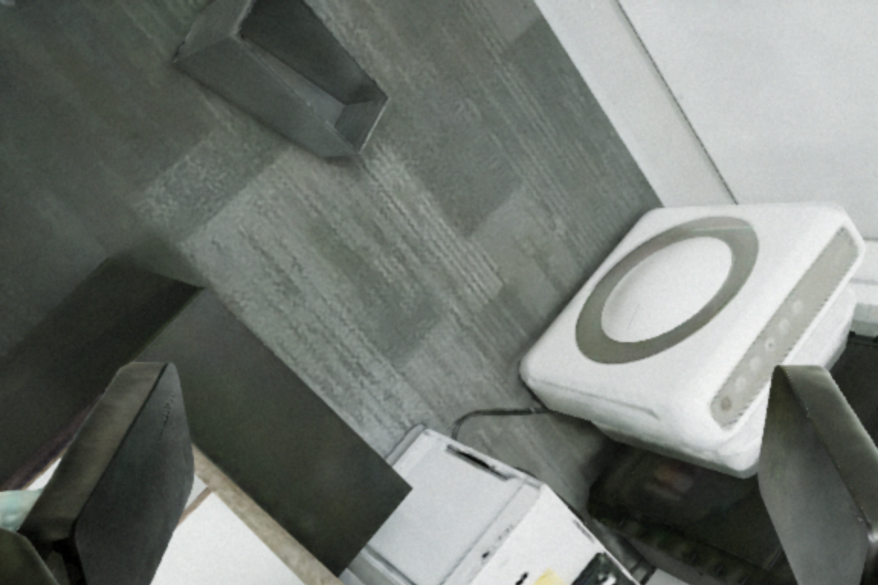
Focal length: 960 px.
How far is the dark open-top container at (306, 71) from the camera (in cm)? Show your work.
Real size ≈ 27.5 cm
Opposite edges: (203, 9), (378, 122)
Size in the image = √((378 − 203)² + (122 − 9)²) = 208 px
Depth = focal length × real size / size in the image = 960 × 27.5 / 208 = 126.9 cm
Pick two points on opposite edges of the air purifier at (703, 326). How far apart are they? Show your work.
Real size ≈ 49.2 cm
Opposite edges: (620, 442), (793, 203)
Size in the image = √((793 − 620)² + (442 − 203)²) = 295 px
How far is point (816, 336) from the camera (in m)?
1.39
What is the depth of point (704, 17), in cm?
156.2
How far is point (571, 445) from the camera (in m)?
1.75
